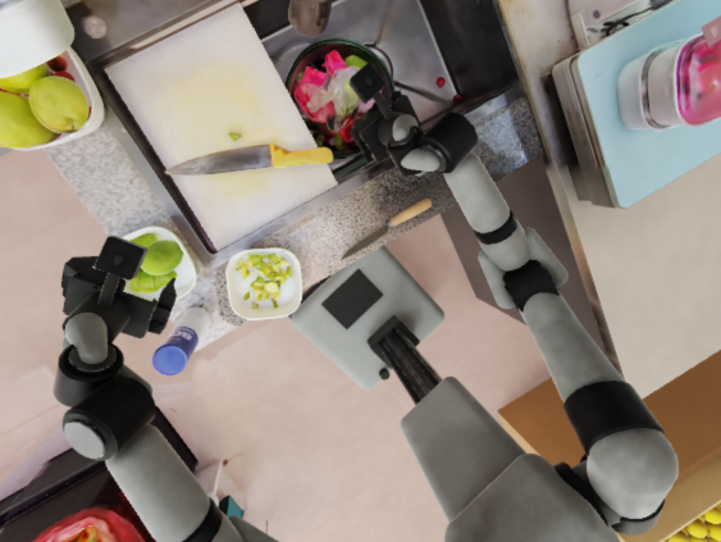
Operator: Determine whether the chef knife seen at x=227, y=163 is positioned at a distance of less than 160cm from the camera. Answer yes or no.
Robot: yes
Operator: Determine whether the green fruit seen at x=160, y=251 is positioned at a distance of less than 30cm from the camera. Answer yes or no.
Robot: no
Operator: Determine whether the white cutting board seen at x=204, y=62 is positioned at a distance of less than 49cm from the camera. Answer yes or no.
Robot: no
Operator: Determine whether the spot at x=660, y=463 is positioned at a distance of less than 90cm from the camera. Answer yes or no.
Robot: yes
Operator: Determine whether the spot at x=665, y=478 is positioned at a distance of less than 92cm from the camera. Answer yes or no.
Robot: yes
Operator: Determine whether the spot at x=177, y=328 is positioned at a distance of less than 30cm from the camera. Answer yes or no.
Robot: no
